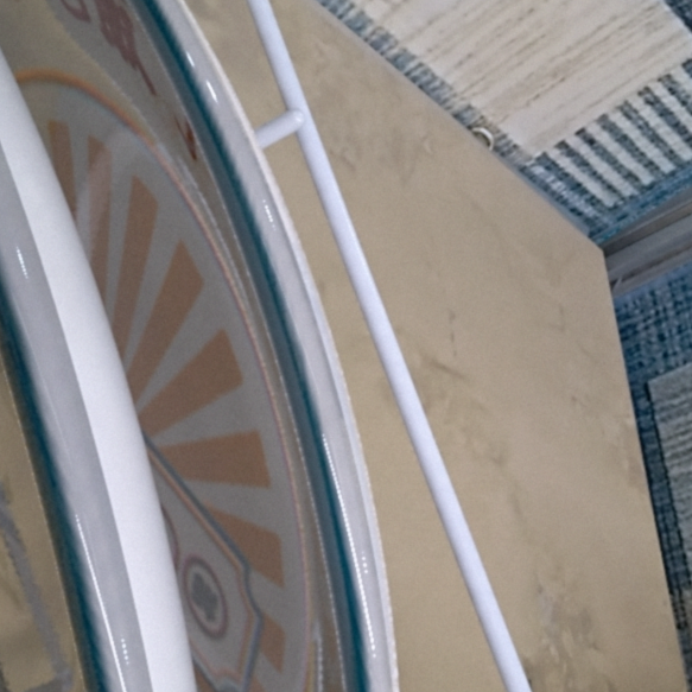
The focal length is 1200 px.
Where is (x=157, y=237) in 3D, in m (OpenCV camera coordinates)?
(-0.026, -0.015, 0.163)

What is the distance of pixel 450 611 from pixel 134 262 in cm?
29.7

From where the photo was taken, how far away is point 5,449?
15.4cm

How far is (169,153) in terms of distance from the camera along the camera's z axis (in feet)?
0.502

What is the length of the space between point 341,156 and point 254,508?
366 millimetres

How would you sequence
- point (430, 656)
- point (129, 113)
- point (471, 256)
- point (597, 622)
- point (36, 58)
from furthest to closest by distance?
1. point (471, 256)
2. point (597, 622)
3. point (430, 656)
4. point (36, 58)
5. point (129, 113)

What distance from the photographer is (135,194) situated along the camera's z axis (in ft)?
0.542

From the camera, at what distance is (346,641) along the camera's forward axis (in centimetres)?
10.6

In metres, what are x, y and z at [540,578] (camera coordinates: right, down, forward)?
(0.081, 0.097, 0.497)

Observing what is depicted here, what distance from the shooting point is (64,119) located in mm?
179

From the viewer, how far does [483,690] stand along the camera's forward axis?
0.433 metres

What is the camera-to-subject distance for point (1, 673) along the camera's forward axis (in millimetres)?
180

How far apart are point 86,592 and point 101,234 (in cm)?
10.2

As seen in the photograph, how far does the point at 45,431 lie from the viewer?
82 mm

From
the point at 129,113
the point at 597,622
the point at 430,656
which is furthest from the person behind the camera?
the point at 597,622

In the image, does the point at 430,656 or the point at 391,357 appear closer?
the point at 391,357

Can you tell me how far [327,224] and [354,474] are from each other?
376mm

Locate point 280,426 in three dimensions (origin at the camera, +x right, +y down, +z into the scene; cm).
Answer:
(-0.8, 1.0, 14.5)

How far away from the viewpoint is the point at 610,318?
2.199 ft

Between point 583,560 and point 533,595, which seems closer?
point 533,595

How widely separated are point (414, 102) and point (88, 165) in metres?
0.423

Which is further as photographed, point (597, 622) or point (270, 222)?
point (597, 622)
